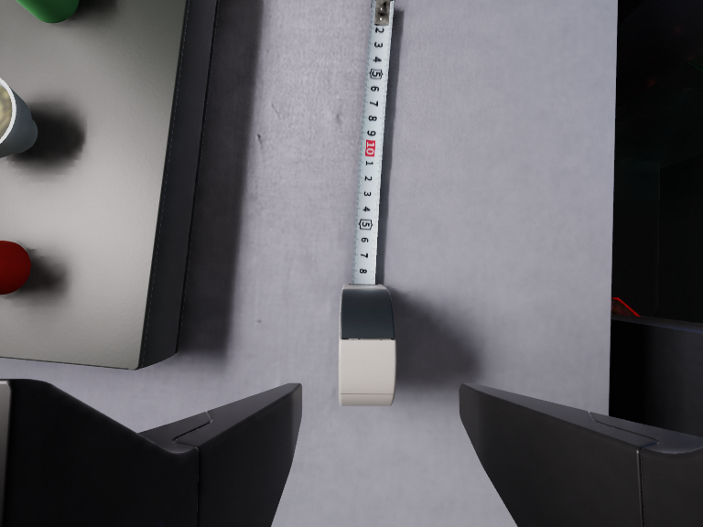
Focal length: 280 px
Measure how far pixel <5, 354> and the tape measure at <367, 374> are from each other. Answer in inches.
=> 7.4
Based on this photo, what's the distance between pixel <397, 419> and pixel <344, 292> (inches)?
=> 3.8
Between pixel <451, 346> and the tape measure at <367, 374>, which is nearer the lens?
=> tape measure at <367, 374>
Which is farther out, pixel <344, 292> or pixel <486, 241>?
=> pixel <486, 241>
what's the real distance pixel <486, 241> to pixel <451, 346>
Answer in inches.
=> 2.8
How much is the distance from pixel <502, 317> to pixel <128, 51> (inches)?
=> 10.6
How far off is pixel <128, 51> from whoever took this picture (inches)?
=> 6.1
